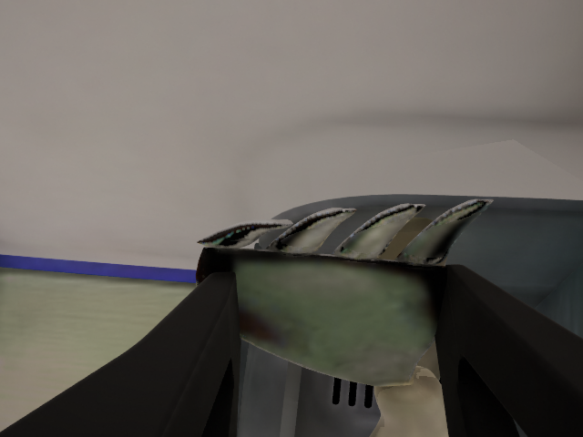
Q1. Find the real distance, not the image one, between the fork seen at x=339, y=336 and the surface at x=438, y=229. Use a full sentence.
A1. The fork seen at x=339, y=336 and the surface at x=438, y=229 sit about 31 millimeters from each other.

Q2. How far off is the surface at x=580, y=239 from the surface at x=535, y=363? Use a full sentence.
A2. The segment joining the surface at x=535, y=363 and the surface at x=580, y=239 has a length of 95 millimeters.

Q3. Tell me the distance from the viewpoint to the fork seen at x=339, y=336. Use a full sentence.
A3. In this image, the depth of the fork seen at x=339, y=336 is roughly 111 millimeters.

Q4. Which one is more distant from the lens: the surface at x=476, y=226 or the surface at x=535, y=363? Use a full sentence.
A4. Comparing the surface at x=535, y=363 and the surface at x=476, y=226, the more distant object is the surface at x=476, y=226.

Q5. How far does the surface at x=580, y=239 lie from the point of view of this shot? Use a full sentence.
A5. Seen from the camera, the surface at x=580, y=239 lies at a depth of 152 millimeters.

